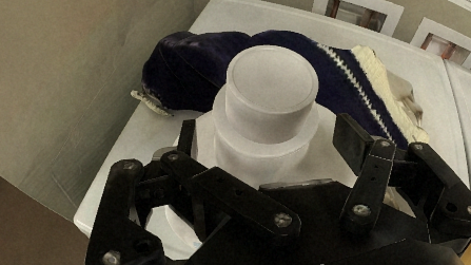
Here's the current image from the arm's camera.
The arm's lateral step to align the jaws with the surface at (411, 116) is 30.1 cm right.
Horizontally, the surface at (410, 135) is offset from the gripper to the right.
The fingertips would come level with the surface at (368, 51) after a forward move of 21.8 cm.
Along the gripper's pointing direction, the surface at (410, 135) lies ahead of the fingertips by 14.8 cm.
Projected onto the approach axis, the distance from the fingertips to the surface at (411, 116) comes to 18.9 cm.
The side offset from the fingertips to the surface at (368, 51) works out to 20.5 cm right.
